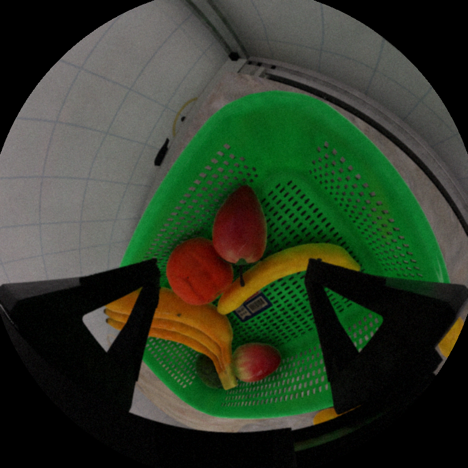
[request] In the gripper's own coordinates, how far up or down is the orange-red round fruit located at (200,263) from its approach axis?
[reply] 3.3 centimetres down.
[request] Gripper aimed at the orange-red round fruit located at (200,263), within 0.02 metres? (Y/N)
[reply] N.
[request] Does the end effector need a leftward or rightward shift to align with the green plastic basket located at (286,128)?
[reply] Right.
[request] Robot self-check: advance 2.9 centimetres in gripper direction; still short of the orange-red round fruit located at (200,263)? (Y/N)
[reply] Y.
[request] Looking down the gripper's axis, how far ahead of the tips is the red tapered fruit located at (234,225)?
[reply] Roughly 6.3 centimetres.
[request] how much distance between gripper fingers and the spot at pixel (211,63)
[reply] Roughly 33.0 centimetres.
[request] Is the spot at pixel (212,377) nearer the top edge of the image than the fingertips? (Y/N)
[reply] N.
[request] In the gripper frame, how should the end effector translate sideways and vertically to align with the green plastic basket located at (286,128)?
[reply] 3.8 centimetres right, then 8.4 centimetres up.
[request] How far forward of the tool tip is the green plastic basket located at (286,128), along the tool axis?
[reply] Roughly 4.7 centimetres.
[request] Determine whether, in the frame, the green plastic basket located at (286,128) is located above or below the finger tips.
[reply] Above.
